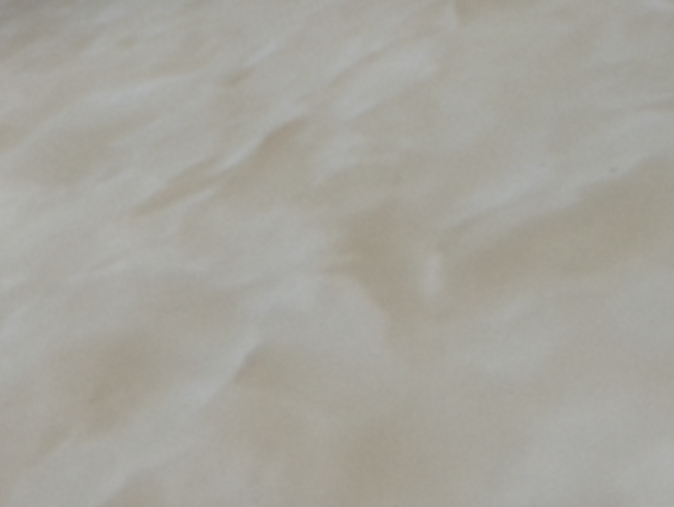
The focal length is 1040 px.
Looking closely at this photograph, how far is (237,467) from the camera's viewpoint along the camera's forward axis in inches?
6.71

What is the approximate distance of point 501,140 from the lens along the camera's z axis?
0.776ft

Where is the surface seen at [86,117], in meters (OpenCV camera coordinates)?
(-0.079, -0.043, 0.324)

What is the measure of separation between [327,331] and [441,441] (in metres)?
0.039

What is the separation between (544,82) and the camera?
0.255m

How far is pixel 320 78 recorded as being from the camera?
29.6 centimetres

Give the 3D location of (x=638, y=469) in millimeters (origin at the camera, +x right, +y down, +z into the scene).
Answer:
(42, 30, 148)

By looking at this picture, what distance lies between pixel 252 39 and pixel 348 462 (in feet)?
0.673

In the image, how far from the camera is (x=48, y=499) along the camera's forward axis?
0.579ft

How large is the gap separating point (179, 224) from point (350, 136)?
0.049 metres

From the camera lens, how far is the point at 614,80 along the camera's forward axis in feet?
0.805

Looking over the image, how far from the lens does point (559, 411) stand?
161 mm

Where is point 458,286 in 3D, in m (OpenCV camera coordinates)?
(0.022, 0.006, 0.195)

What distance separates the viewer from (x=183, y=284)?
0.731 feet

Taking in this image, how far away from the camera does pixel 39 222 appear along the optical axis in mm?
269
